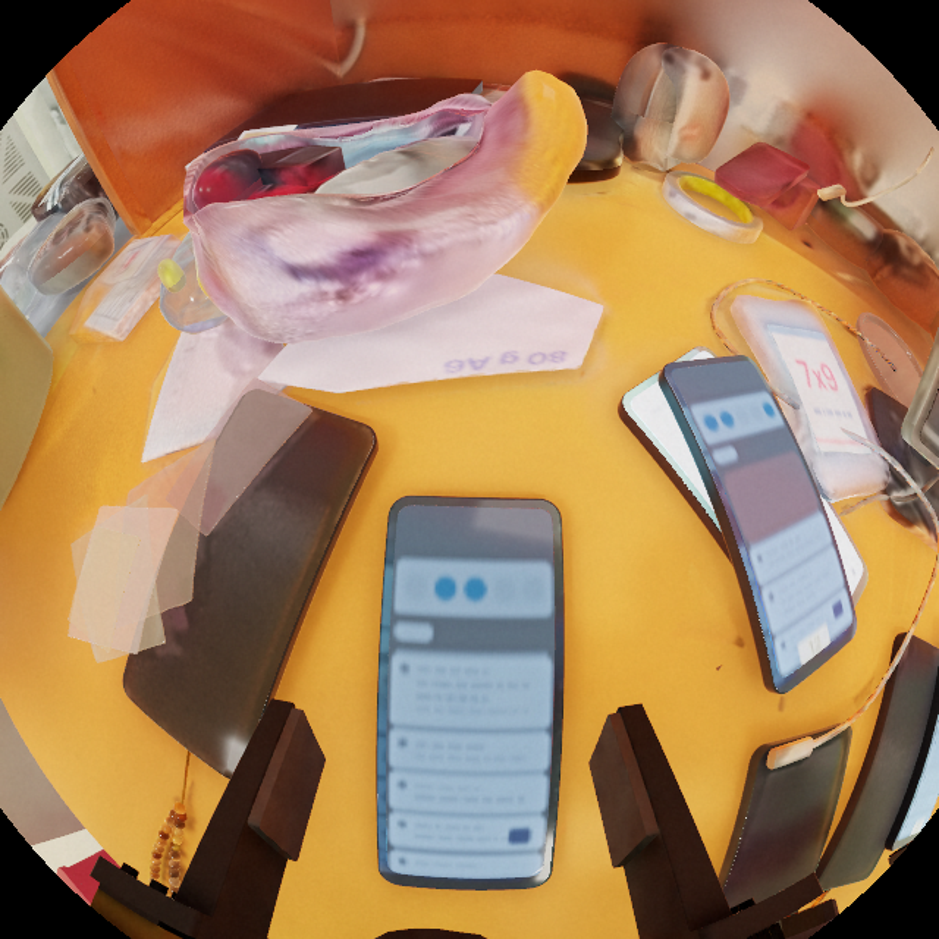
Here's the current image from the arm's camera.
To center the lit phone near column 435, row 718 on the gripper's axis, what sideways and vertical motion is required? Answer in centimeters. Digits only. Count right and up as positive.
[-0.8, -2.4]
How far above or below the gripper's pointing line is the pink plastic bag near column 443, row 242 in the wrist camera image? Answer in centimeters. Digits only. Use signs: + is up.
13.8
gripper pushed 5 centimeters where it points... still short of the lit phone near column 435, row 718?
no
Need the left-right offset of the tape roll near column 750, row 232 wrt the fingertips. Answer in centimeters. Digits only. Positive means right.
24.1
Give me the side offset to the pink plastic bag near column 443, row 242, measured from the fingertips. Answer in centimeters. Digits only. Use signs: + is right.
-0.6
